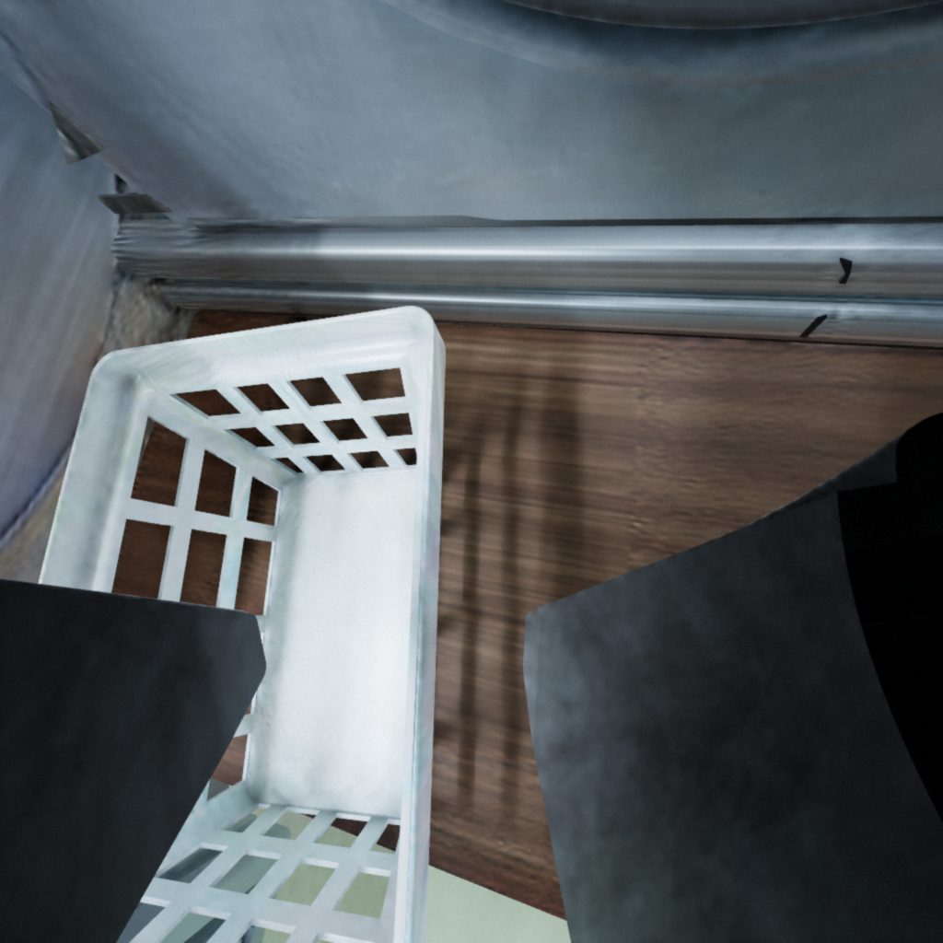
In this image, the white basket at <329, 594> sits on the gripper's left.
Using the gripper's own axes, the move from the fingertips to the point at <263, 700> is 5.6 centimeters left, 7.7 centimeters down and 5.8 centimeters forward.
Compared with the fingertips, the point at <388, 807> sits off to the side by 1.2 centimeters left.
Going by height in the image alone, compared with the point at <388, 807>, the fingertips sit higher.
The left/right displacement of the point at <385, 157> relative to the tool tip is 1.0 centimeters left.
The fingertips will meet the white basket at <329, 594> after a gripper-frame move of 3.6 centimeters left, 4.7 centimeters down and 7.5 centimeters forward.
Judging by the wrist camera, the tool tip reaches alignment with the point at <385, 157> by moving up.
